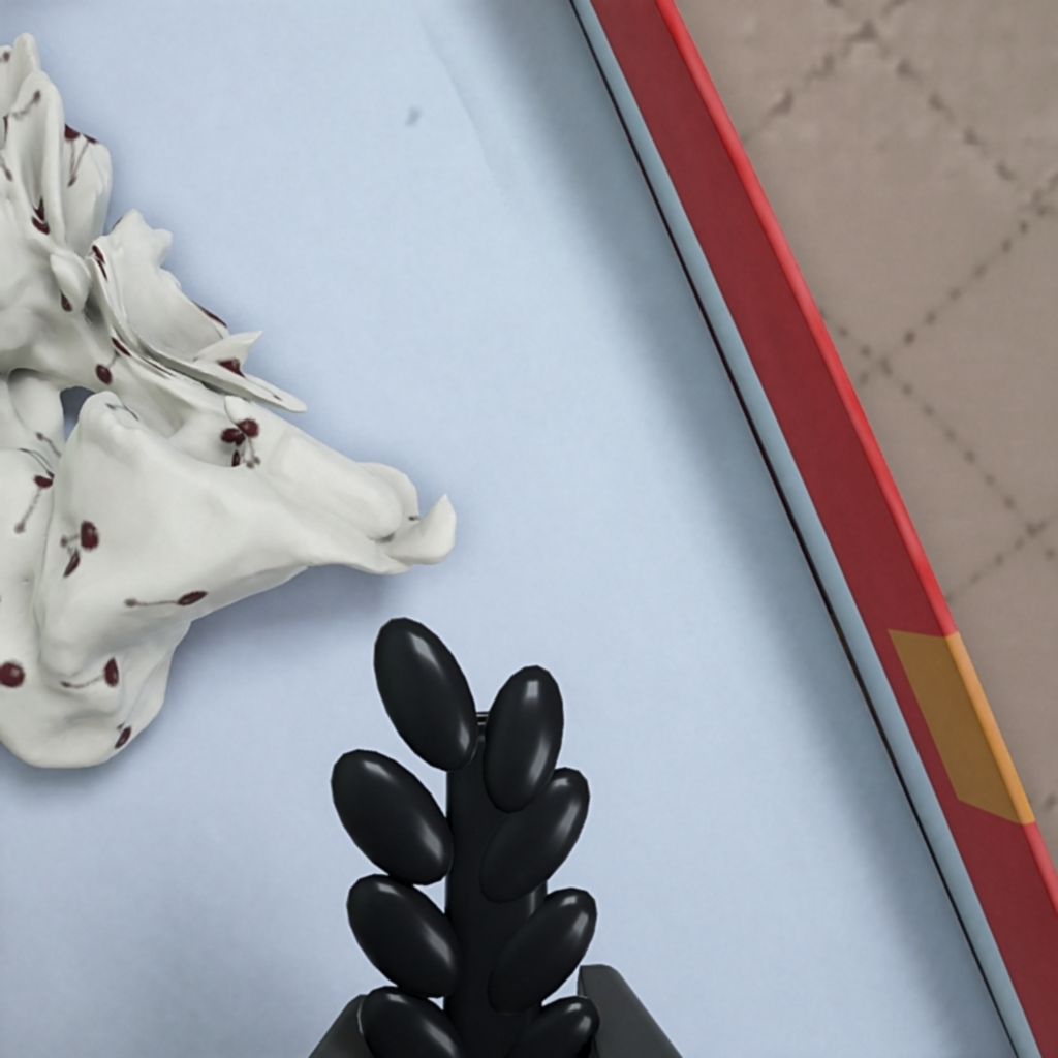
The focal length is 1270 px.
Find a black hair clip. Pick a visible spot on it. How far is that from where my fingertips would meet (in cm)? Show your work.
Where the fingertips would meet: pixel (484, 1037), depth ≈ 11.0 cm
Black hair clip: pixel (508, 981), depth ≈ 8.9 cm
Forward = object depth − fingertip depth = 8.9 − 11.0 = -2.1 cm
Right of the fingertips ≈ 0.2 cm
Down from the fingertips ≈ -1.3 cm
Straight-line distance = √(forward² + right² + down²) = √((-2.1)² + 0.2² + (-1.3)²) = 2.5 cm
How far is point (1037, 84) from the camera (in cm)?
17.9
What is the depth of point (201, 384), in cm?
15.6
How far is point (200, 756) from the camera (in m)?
0.178
